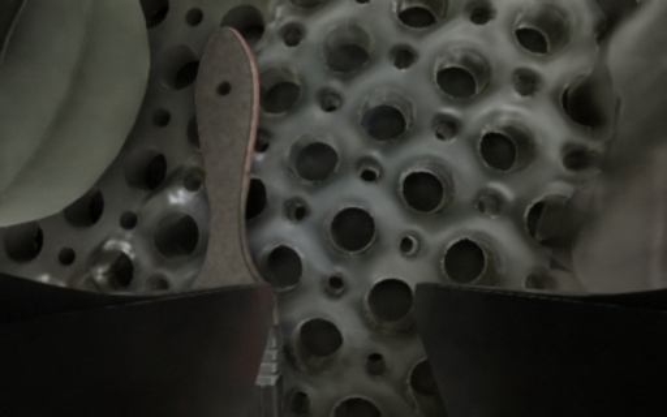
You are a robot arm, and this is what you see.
the flat paintbrush at x=228, y=176 distance from lens (cm)	13.2
depth difference (the point at x=605, y=116 farther than the point at x=156, y=412) (cm)	7.7
the point at x=334, y=173 z-depth (cm)	13.5
depth order the point at x=227, y=155 vs the point at x=581, y=381 - farther	point at x=227, y=155
